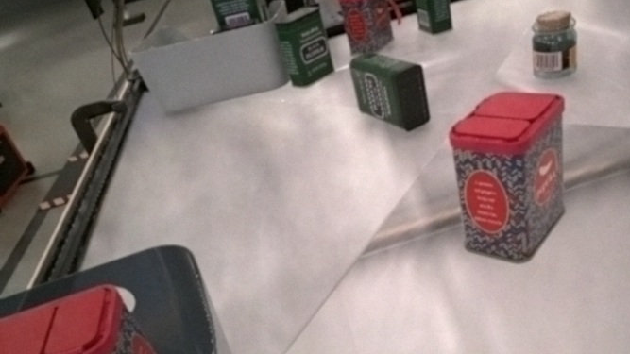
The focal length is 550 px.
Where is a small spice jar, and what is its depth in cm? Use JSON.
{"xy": [556, 32], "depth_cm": 50.8}
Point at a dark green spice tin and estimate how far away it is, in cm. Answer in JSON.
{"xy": [374, 80], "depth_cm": 51.0}
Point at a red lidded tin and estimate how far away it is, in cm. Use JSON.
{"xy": [505, 172], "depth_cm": 29.3}
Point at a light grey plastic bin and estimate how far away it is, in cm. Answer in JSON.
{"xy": [189, 76], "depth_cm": 68.9}
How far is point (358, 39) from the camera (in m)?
0.73
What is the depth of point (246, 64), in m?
0.68
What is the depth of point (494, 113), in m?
0.31
